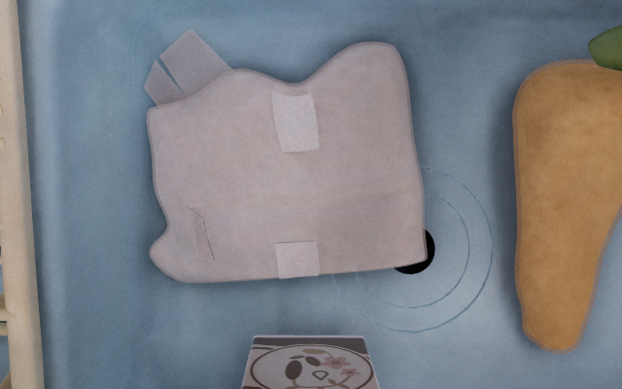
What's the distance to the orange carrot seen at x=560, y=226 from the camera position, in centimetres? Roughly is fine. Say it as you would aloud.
twenty-one centimetres

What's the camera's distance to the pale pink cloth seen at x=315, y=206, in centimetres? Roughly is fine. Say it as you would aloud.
twenty-two centimetres

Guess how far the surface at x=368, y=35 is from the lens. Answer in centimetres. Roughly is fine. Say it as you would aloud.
twenty-three centimetres

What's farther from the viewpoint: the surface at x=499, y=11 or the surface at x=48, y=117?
the surface at x=499, y=11

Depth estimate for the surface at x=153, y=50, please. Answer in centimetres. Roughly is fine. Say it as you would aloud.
twenty-three centimetres

